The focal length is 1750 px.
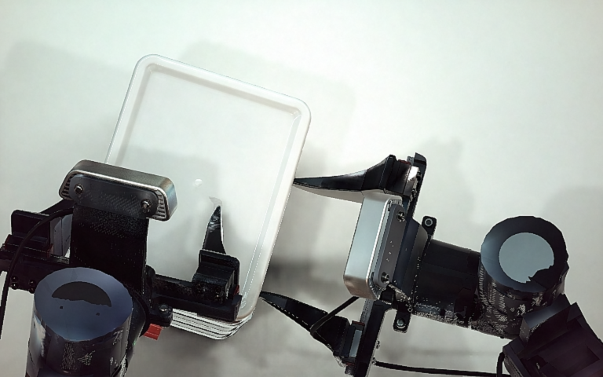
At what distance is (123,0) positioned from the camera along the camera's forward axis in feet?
4.762

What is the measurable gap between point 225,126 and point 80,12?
0.228 m

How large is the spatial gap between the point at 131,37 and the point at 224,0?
8.4cm

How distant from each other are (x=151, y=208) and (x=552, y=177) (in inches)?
17.79

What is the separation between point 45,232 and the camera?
121.6 centimetres

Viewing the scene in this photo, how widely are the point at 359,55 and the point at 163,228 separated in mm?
285

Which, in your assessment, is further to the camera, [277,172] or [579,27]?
[579,27]

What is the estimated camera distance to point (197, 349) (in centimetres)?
141.1

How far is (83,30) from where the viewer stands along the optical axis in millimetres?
1443

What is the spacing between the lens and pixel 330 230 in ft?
4.721

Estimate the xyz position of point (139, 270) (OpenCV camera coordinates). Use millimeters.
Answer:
(-107, 54, 1160)

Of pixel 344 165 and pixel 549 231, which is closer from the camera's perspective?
pixel 549 231

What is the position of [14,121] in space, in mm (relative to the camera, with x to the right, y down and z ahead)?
(-234, -55, 1425)

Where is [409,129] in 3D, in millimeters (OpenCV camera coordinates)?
(90, -49, 1460)

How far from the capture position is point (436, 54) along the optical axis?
147.3cm

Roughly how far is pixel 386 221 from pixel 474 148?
268 mm

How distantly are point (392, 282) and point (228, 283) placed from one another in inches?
4.70

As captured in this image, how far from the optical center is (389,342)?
1.429 meters

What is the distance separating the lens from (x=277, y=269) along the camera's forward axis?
1429mm

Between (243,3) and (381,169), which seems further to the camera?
(243,3)

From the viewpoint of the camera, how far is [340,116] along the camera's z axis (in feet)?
4.775
